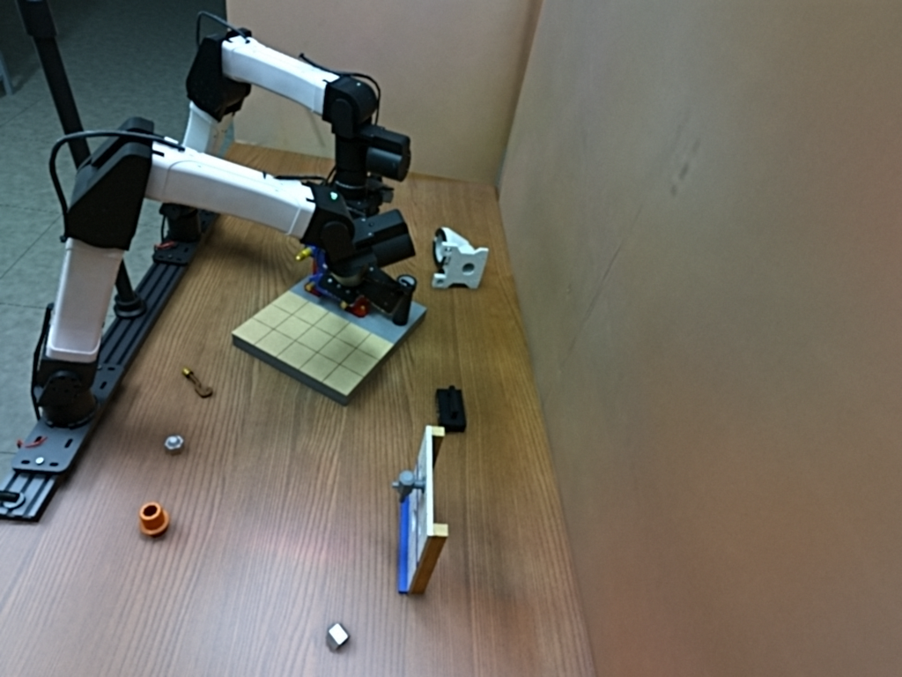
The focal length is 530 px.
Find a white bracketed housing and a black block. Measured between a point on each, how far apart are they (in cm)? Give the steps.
White bracketed housing: pixel (454, 247), depth: about 118.2 cm
Black block: pixel (451, 415), depth: about 93.2 cm
Difference in the image plane: about 34.2 cm
Depth difference = 118.2 - 93.2 = 25.0 cm
Distance = sqrt(difference in the image plane^2 + depth difference^2) = sqrt(34.2^2 + 25.0^2) = 42.4 cm
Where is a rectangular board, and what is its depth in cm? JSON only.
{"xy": [322, 346], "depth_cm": 98.8}
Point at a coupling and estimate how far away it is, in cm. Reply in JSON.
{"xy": [153, 522], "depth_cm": 69.2}
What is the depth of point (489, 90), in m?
1.51
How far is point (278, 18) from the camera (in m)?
1.37
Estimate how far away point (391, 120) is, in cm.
154.3
